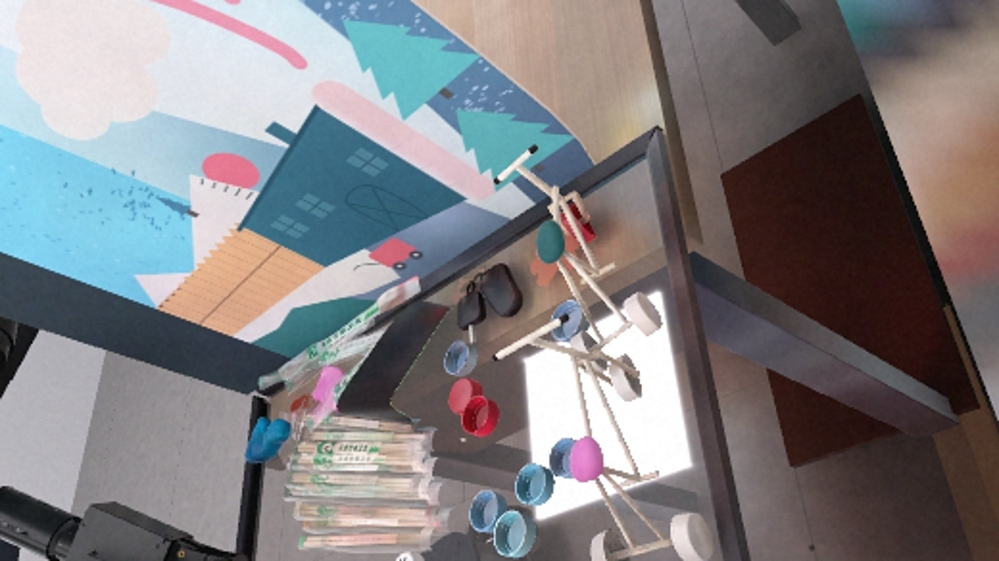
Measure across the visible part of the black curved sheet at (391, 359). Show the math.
True span ≈ 11.8 cm
Edges: (372, 418), (411, 303)
Span in pixels = sqrt((411 - 372)^2 + (418 - 303)^2) = 121 px
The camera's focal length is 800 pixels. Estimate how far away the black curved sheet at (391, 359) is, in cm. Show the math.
Distance from the camera = focal length * true span / span in pixels = 800 * 11.8 / 121 = 78.0 cm
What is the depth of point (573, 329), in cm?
62.3
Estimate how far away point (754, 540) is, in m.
1.324
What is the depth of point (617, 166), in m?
0.644
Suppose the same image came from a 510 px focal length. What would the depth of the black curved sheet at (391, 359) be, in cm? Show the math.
Distance from the camera = focal length * true span / span in pixels = 510 * 11.8 / 121 = 49.7 cm
